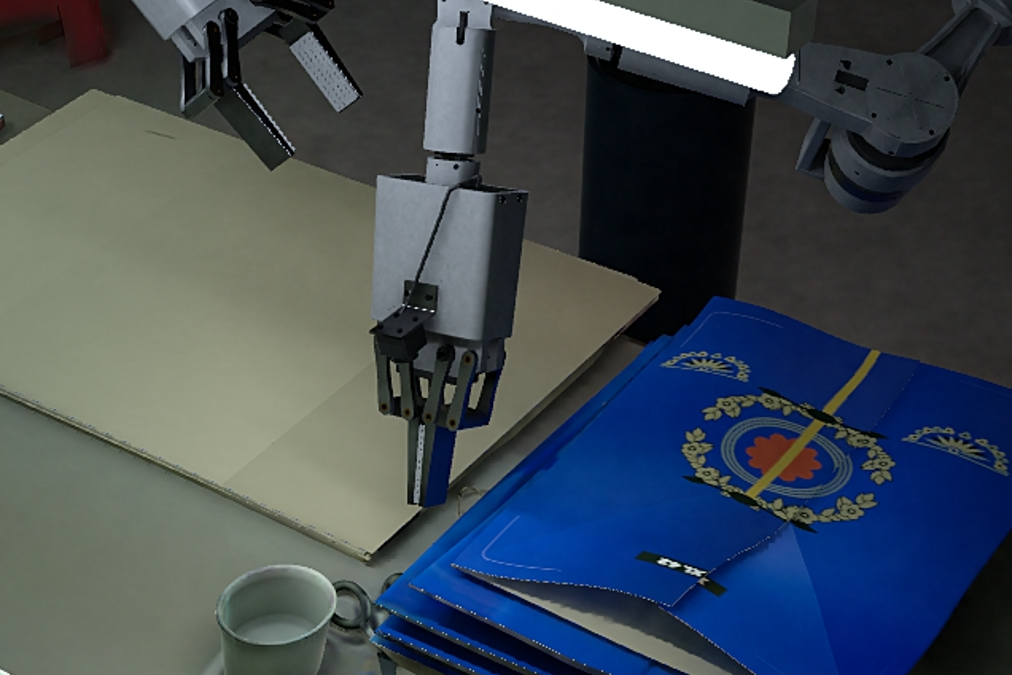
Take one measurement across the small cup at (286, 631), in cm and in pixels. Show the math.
Physical size ≈ 6.9 cm
Opposite edges: (221, 631), (327, 631)
Apparent size = 327 - 221 = 106 px
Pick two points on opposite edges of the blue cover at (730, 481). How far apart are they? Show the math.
Physical size ≈ 28.7 cm
Opposite edges: (592, 424), (971, 582)
Apparent size = √((971 - 592)² + (582 - 424)²) = 411 px
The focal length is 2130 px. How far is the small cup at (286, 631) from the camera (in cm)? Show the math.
Depth = focal length × physical size / apparent size = 2130 × 6.9 / 106 = 138.7 cm
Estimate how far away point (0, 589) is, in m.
1.483
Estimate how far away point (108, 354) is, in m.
1.671
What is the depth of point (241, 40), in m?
1.382
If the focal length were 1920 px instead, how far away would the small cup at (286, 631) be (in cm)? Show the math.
Depth = focal length × physical size / apparent size = 1920 × 6.9 / 106 = 125.0 cm
